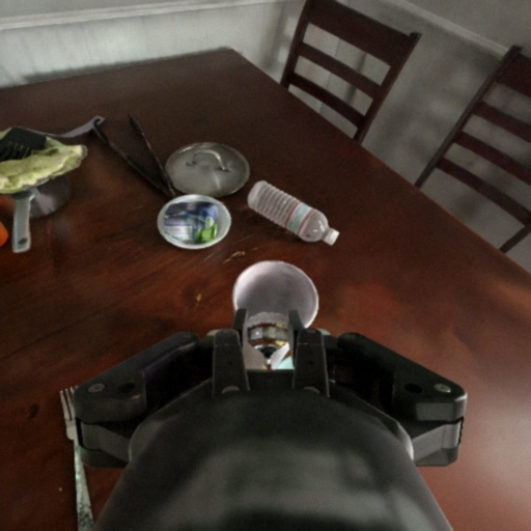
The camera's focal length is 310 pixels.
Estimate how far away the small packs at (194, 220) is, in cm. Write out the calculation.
Physical size ≈ 8.8 cm
Edges: (163, 220), (214, 220)
Apparent size = 214 − 163 = 51 px
Depth = focal length × physical size / apparent size = 310 × 8.8 / 51 = 53.5 cm
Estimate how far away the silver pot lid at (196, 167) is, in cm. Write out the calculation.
Physical size ≈ 19.2 cm
Edges: (165, 164), (248, 174)
Apparent size = √((248 − 165)² + (174 − 164)²) = 84 px
Depth = focal length × physical size / apparent size = 310 × 19.2 / 84 = 70.9 cm
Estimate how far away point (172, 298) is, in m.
0.53
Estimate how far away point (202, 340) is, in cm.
15.5
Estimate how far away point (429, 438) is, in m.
0.10
